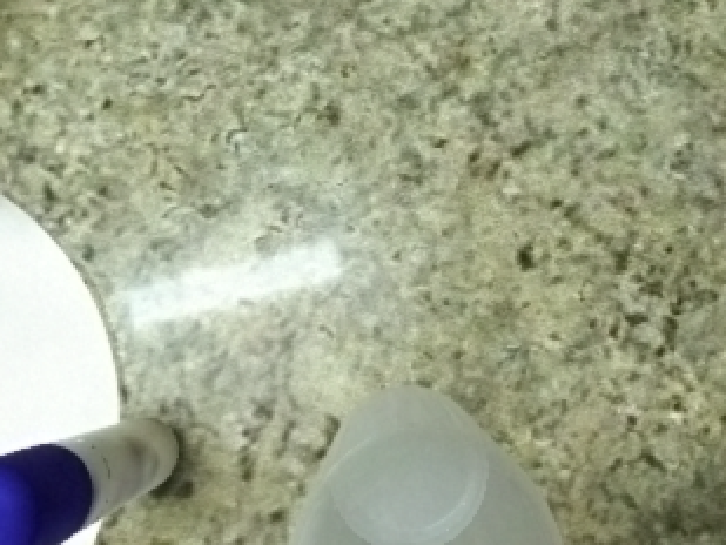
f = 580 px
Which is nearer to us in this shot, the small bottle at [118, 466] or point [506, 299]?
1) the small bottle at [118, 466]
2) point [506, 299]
1) the small bottle at [118, 466]
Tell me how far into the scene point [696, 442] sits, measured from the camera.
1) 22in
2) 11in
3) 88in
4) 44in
2) 11in
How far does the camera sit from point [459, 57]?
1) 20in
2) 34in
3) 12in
3) 12in
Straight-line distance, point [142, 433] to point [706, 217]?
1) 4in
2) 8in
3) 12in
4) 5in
3) 12in
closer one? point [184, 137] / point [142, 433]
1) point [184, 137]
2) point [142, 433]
2) point [142, 433]
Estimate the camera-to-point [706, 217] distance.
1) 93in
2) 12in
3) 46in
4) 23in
2) 12in
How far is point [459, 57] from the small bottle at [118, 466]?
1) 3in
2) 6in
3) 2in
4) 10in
4) 10in
